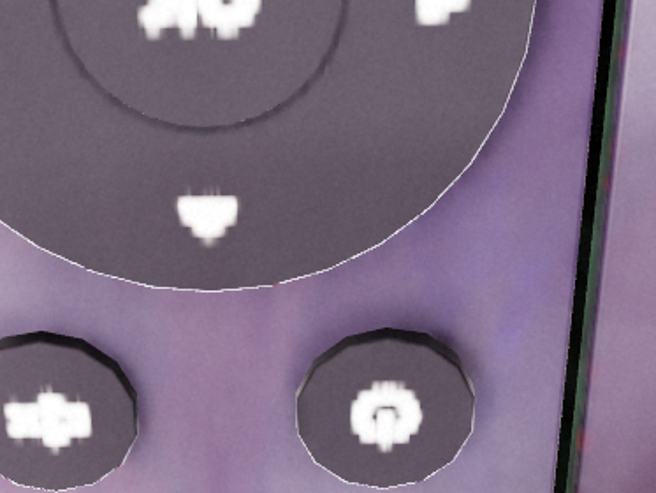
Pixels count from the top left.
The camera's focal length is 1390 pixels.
the spot at (526, 312) observed depth (cm): 8.3
the spot at (542, 125) camera depth (cm): 7.8
depth to the spot at (185, 377) (cm): 8.3
the spot at (120, 36) distance from lens (cm): 7.2
estimated depth of the spot at (182, 176) (cm): 7.6
